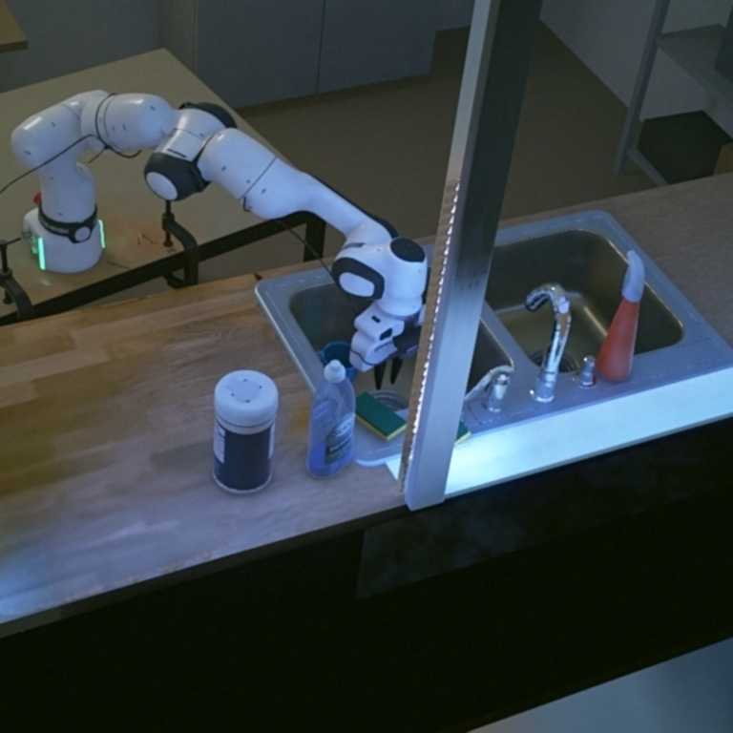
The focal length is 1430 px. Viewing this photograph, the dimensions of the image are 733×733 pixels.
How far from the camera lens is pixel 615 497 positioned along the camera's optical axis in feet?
9.627

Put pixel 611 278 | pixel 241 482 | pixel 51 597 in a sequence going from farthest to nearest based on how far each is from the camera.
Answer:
pixel 611 278
pixel 241 482
pixel 51 597

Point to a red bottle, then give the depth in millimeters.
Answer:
(617, 362), 2768 millimeters

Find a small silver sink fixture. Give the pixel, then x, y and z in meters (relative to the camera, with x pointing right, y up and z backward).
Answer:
(588, 379), at (0.430, -0.025, -2.773)

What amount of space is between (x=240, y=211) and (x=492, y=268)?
1.988 feet

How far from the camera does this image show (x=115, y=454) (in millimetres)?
2538

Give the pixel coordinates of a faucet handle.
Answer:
[494, 394]

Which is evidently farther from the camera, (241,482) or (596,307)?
(596,307)

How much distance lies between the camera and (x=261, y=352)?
276.8 centimetres

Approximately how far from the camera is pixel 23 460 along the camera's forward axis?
8.228ft

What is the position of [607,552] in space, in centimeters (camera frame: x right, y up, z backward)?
(49.9, -38.5, -296.3)

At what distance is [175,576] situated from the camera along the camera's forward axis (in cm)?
237.4

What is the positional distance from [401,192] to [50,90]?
142.1cm

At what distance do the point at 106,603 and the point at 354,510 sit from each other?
0.455 m

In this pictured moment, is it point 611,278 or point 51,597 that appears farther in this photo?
point 611,278

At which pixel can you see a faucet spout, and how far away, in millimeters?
(534, 302), 2688 millimeters

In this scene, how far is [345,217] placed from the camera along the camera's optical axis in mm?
2786

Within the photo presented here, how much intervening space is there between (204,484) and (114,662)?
0.346m

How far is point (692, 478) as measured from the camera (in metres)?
2.995

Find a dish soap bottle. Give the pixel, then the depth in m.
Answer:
[323,429], 2.454 m

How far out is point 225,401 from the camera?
7.793 feet

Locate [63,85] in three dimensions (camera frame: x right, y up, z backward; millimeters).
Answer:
(-763, 708, -3603)
